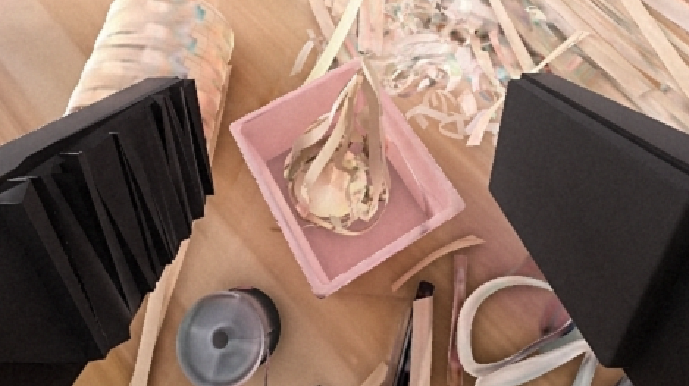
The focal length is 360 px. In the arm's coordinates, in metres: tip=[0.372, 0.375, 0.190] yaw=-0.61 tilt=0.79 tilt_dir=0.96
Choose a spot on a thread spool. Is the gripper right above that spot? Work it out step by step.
Thread spool: at (219, 329)
Going straight down, the gripper lands at: (352, 234)
Gap right in the picture ≈ -0.071 m
Gap up in the picture ≈ -0.055 m
Picture right, in the arm's axes = (cos(yaw), sin(yaw)) = (cos(-0.61), sin(-0.61)) = (0.820, -0.573)
Picture up, in the arm's axes = (-sin(yaw), cos(yaw)) = (0.573, 0.820)
Move = gap right · picture right + gap up · picture up = -0.071 · (0.820, -0.573) + (-0.055) · (0.573, 0.820) = (-0.090, -0.004) m
Goal = tip + move = (0.372, 0.375) + (-0.090, -0.004) = (0.282, 0.371) m
Length of the move = √((-0.090)² + (-0.004)²) = 0.090 m
Lined up (within 0.02 m)? 0.090 ≥ 0.02, so no
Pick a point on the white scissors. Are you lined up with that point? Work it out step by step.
White scissors: at (506, 376)
Going straight down, the gripper lands at: (352, 234)
Gap right in the picture ≈ 0.088 m
Gap up in the picture ≈ -0.082 m
Picture right, in the arm's axes = (cos(yaw), sin(yaw)) = (cos(-0.61), sin(-0.61)) = (0.820, -0.573)
Picture up, in the arm's axes = (-sin(yaw), cos(yaw)) = (0.573, 0.820)
Move = gap right · picture right + gap up · picture up = 0.088 · (0.820, -0.573) + (-0.082) · (0.573, 0.820) = (0.025, -0.118) m
Goal = tip + move = (0.372, 0.375) + (0.025, -0.118) = (0.397, 0.257) m
Length of the move = √(0.025² + (-0.118)²) = 0.121 m
Lined up (within 0.02 m)? 0.121 ≥ 0.02, so no
